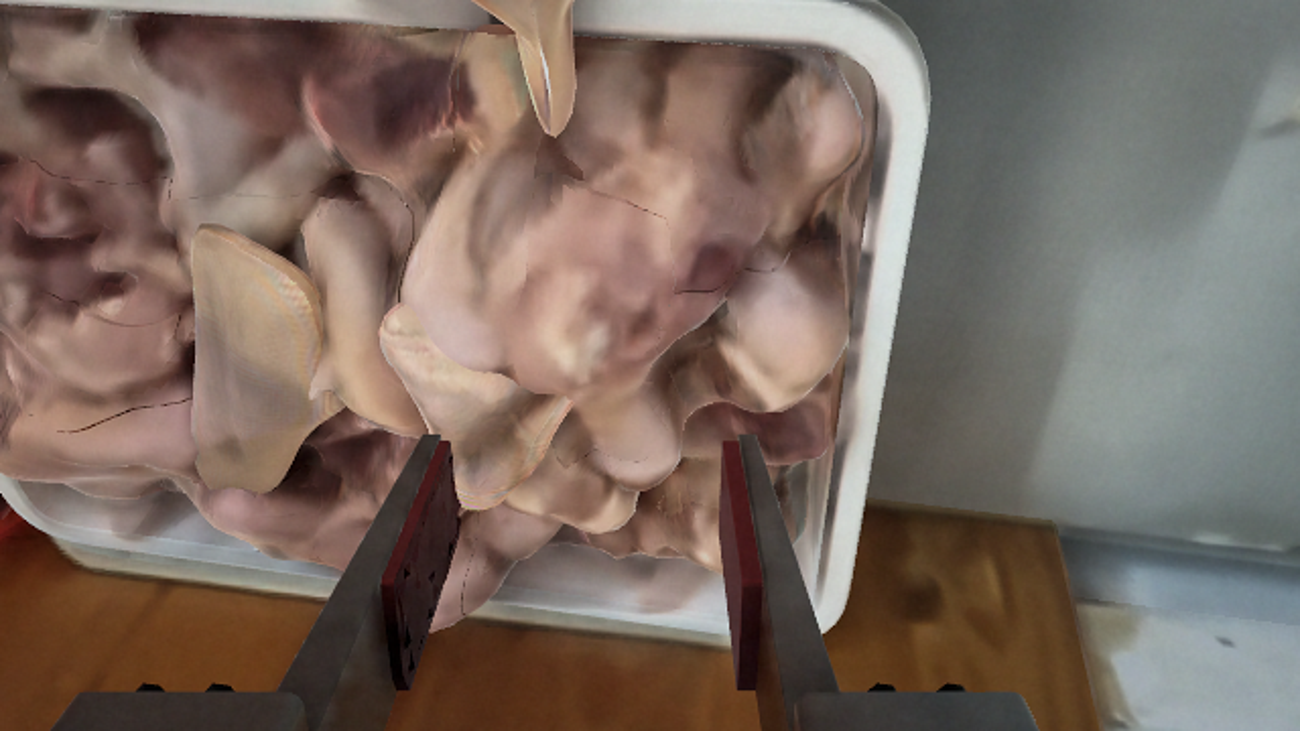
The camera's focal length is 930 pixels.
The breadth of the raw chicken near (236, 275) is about 4 cm.
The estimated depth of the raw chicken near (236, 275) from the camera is 29 cm.
